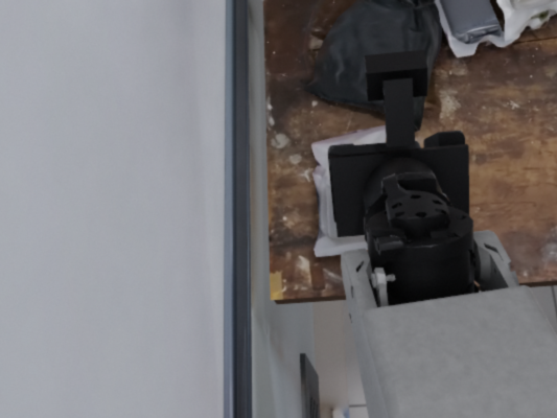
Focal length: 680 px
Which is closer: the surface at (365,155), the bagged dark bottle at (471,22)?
surface at (365,155)

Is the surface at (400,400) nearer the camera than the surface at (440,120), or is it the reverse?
surface at (400,400)

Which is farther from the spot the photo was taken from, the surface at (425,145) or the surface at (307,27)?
surface at (307,27)

